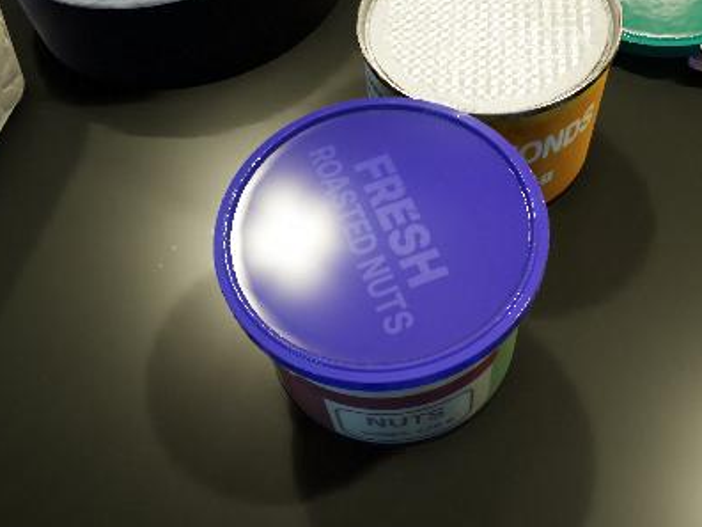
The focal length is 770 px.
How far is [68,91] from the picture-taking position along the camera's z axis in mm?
333

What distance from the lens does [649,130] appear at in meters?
0.292

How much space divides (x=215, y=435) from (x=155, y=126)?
136mm

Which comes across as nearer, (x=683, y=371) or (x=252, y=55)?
(x=683, y=371)

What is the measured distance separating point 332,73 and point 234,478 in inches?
6.69

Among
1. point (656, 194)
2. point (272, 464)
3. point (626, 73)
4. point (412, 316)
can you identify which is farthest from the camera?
point (626, 73)

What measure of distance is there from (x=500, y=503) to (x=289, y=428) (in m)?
0.069

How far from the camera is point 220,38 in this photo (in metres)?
0.306

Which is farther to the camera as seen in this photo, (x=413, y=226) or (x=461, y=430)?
(x=461, y=430)

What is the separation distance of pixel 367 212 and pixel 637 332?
0.106 m

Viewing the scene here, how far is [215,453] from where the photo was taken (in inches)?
9.72

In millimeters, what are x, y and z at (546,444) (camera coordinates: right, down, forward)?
(60, 55, 238)

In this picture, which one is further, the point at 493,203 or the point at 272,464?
the point at 272,464

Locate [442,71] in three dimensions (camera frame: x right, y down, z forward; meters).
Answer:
(0.029, -0.060, 0.240)

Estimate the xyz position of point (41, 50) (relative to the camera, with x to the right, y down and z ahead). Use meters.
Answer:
(-0.141, -0.097, 0.348)

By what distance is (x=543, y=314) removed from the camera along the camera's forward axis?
10.19 inches

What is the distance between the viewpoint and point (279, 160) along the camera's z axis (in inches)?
8.66

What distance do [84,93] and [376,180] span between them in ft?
0.585

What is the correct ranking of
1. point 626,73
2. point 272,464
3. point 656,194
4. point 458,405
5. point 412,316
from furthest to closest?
point 626,73, point 656,194, point 272,464, point 458,405, point 412,316

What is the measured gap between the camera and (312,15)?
1.075 feet

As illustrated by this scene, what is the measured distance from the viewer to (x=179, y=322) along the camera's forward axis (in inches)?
10.69

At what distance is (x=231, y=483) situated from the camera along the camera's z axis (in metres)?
0.242
